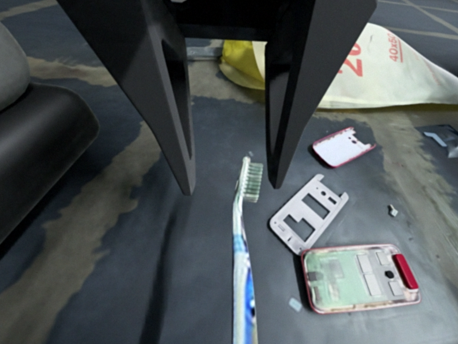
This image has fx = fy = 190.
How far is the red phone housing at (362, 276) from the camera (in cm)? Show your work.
True span ≈ 10.8 cm
Edge pixels: (305, 282), (411, 272)
Apparent span = √((411 − 305)² + (282 − 272)²) = 106 px
Depth = focal length × true span ÷ apparent span = 190 × 10.8 ÷ 106 = 19.4 cm
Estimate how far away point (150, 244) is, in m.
0.198
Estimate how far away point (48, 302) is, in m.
0.162
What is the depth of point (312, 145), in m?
0.302
